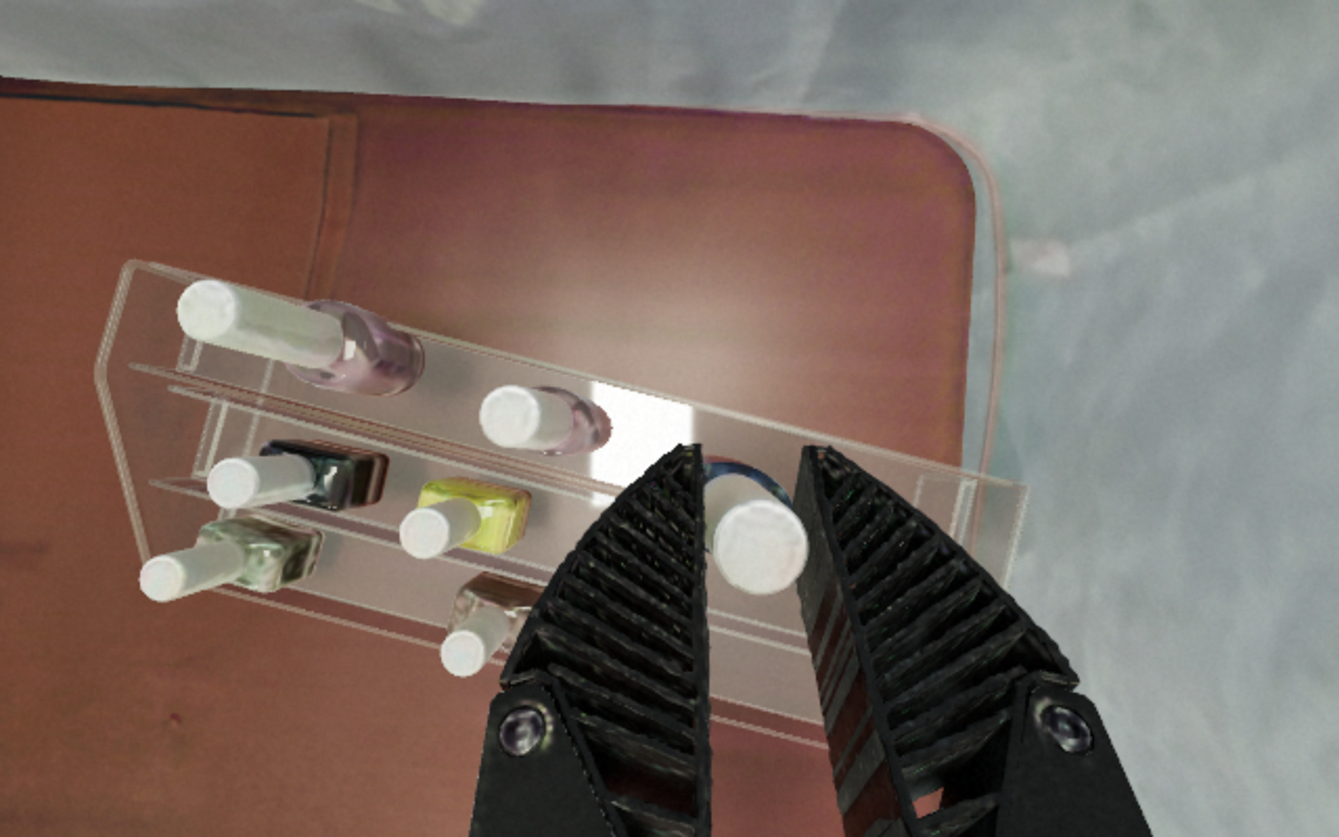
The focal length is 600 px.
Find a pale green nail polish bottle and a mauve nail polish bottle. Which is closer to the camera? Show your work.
Pale green nail polish bottle: at (268, 563), depth ≈ 23.7 cm
Mauve nail polish bottle: at (400, 352), depth ≈ 20.6 cm
Depths: 20.6 < 23.7
Closer: mauve nail polish bottle
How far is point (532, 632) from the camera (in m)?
0.078
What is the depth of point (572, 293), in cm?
28.7
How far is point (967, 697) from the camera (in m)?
0.071
